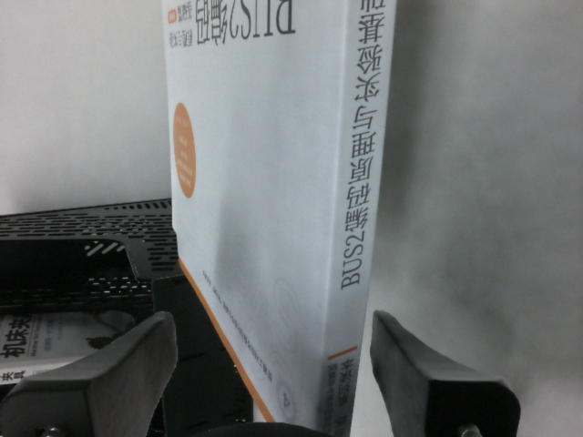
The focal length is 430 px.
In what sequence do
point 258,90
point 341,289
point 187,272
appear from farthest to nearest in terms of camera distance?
point 187,272 > point 258,90 > point 341,289

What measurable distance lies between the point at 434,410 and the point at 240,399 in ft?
1.27

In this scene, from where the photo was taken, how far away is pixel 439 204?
18.1cm

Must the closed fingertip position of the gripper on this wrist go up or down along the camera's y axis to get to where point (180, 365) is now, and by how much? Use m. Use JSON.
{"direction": "down", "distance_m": 0.087}

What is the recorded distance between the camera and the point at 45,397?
0.11 m

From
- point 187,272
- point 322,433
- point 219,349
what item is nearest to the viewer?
point 322,433

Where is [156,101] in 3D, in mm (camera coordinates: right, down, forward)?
(-179, -155, 575)

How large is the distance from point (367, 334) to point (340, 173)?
0.16m

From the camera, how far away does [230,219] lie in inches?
6.89

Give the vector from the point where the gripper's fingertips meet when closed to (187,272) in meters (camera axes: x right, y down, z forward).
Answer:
(-0.056, -0.015, 0.084)

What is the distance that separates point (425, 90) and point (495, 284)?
8.2cm

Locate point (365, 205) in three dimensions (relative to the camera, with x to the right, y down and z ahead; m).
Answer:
(0.019, -0.003, 0.110)

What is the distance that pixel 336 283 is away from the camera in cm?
11.4

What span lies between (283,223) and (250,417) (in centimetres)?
38.7

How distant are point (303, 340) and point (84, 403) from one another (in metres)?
0.06

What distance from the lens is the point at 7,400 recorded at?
0.358 feet

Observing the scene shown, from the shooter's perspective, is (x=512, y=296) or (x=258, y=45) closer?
(x=258, y=45)

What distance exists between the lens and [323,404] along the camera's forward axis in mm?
128

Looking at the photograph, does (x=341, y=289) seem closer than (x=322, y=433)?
No

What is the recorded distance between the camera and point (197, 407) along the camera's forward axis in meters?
0.42

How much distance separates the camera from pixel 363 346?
24.8 centimetres

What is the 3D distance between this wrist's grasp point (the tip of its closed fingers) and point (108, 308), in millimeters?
356

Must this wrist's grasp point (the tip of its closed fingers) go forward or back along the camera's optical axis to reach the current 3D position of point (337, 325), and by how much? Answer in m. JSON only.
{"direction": "back", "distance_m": 0.064}

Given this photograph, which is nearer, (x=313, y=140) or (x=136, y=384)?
(x=313, y=140)

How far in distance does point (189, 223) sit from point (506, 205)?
162 millimetres

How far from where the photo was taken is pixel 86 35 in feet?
1.63

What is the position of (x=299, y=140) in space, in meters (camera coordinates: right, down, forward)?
(0.002, -0.021, 0.115)
